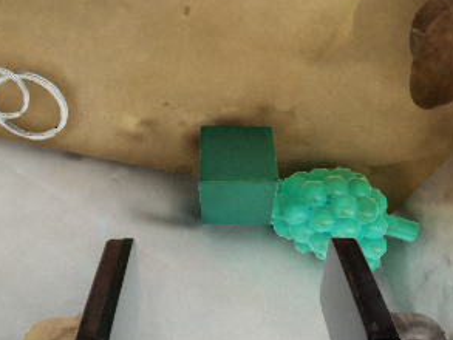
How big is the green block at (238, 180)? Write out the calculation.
True size: about 4.0 cm
Edges: (238, 125), (238, 224)
Size in the image = 224 - 125 = 99 px
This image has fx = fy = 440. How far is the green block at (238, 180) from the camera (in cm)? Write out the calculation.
Distance = focal length * true size / size in the image = 440 * 4.0 / 99 = 17.8 cm
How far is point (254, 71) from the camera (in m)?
0.155
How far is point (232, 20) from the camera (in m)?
0.137
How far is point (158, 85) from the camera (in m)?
0.159
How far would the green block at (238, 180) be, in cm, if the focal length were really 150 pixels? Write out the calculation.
Distance = focal length * true size / size in the image = 150 * 4.0 / 99 = 6.1 cm
